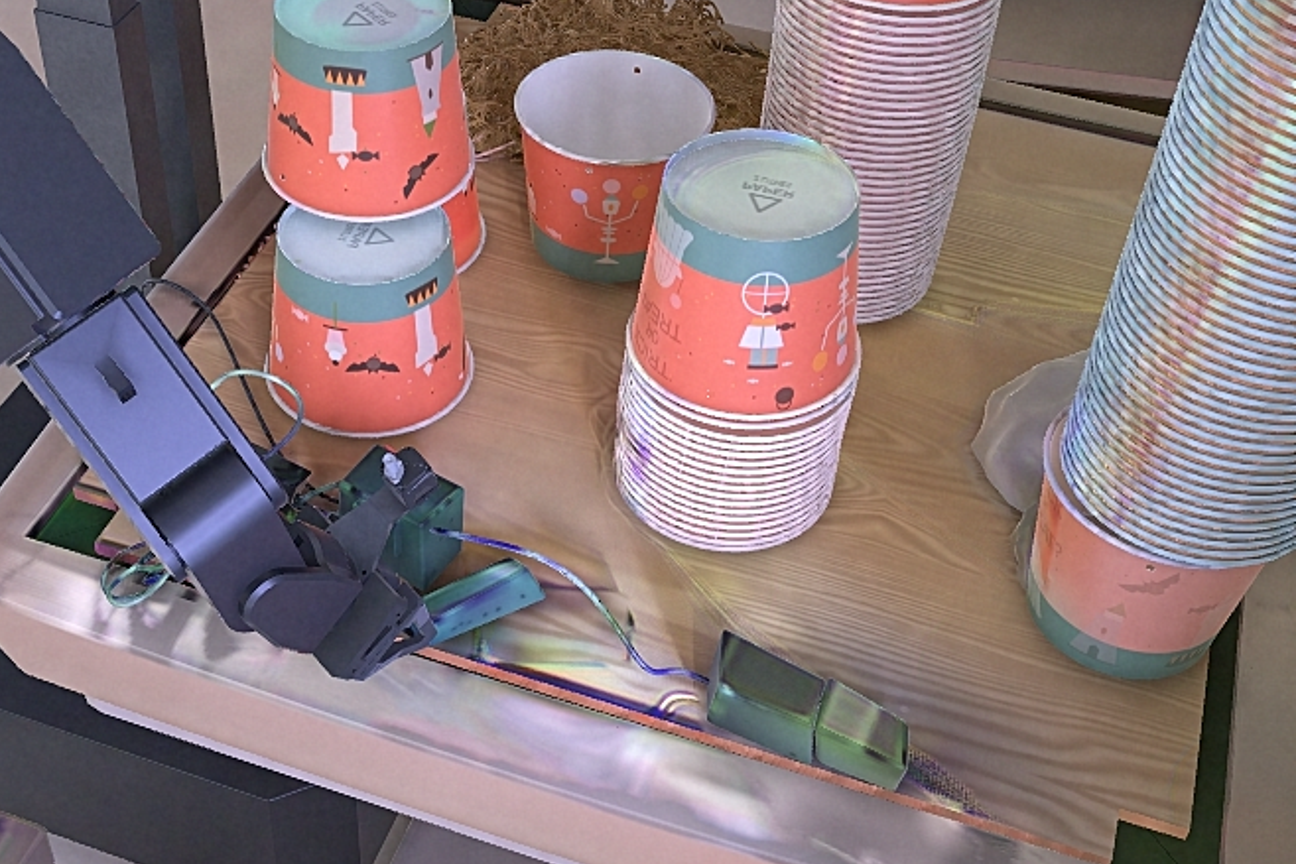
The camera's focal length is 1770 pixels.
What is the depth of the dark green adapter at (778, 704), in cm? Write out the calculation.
True size ≈ 13.9 cm
Opposite edges: (709, 672), (907, 764)
Size in the image = √((907 - 709)² + (764 - 672)²) = 218 px
Depth = focal length · true size / size in the image = 1770 · 13.9 / 218 = 112.9 cm
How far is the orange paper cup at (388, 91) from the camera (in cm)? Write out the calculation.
True size ≈ 14.1 cm
Opposite edges: (270, 91), (462, 91)
Size in the image = 462 - 270 = 192 px
Depth = focal length · true size / size in the image = 1770 · 14.1 / 192 = 130.0 cm
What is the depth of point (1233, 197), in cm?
93.8
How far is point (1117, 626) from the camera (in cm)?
116.1
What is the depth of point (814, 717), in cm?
111.6
